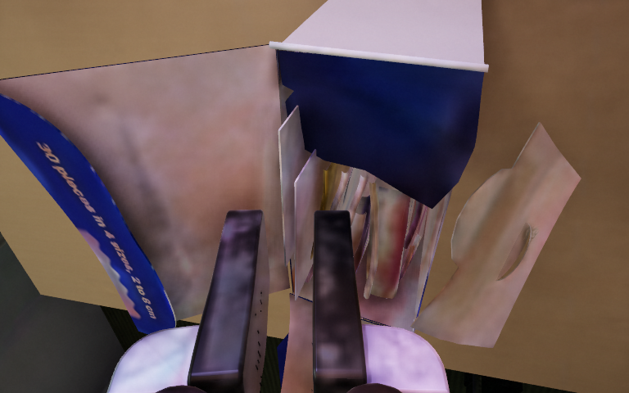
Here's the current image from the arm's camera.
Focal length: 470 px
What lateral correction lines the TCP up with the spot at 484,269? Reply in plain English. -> Best guess: 1.9 inches to the right.
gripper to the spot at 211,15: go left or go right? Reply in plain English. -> My answer: left.
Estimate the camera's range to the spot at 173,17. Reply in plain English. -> Approximately 7.8 inches.
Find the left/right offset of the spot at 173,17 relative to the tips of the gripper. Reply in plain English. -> 2.2 inches to the left.
